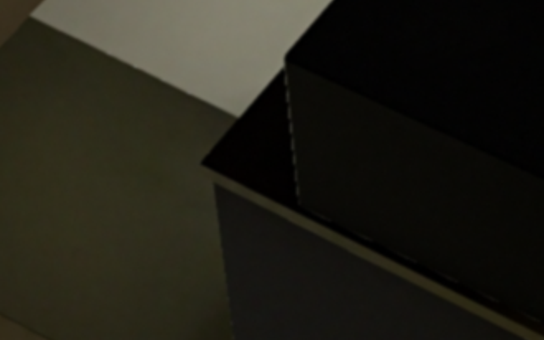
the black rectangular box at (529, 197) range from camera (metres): 4.20
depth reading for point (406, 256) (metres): 4.46
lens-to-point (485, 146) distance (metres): 4.19
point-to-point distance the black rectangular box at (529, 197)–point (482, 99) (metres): 0.13
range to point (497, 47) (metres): 4.29
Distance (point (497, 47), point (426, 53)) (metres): 0.09
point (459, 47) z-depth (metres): 4.30
